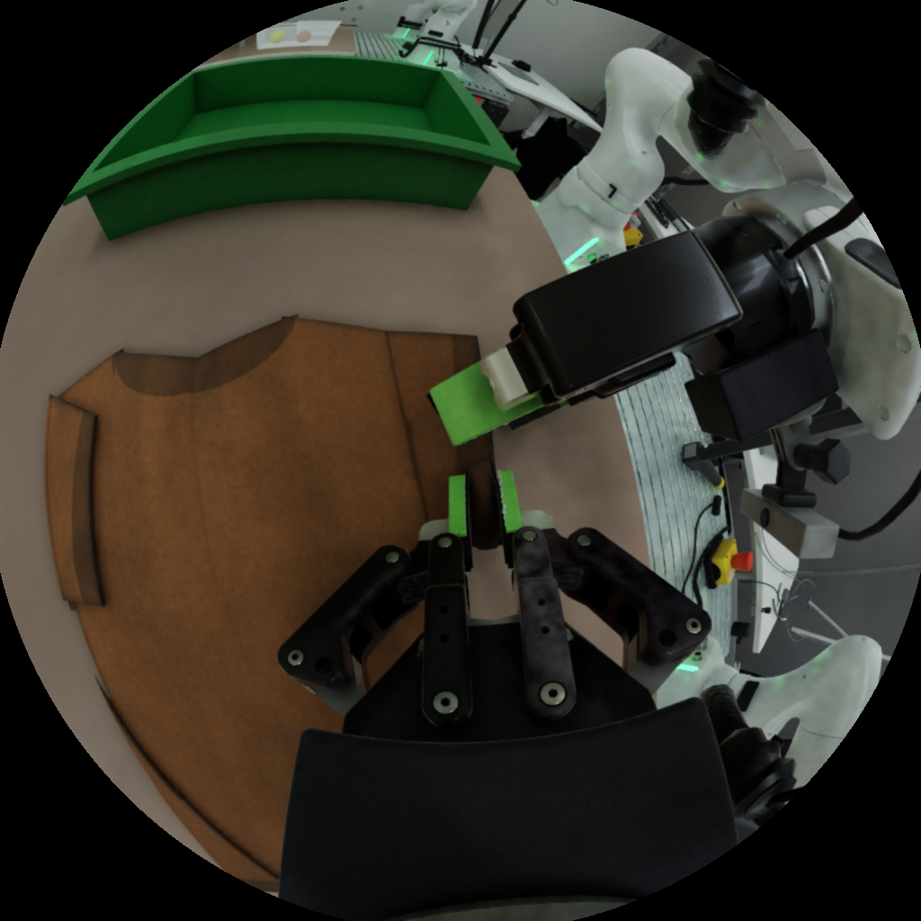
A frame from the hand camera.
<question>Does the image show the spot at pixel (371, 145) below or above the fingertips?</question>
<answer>above</answer>
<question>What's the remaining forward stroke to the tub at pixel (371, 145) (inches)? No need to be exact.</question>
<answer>5</answer>
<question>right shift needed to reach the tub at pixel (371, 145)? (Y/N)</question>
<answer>N</answer>
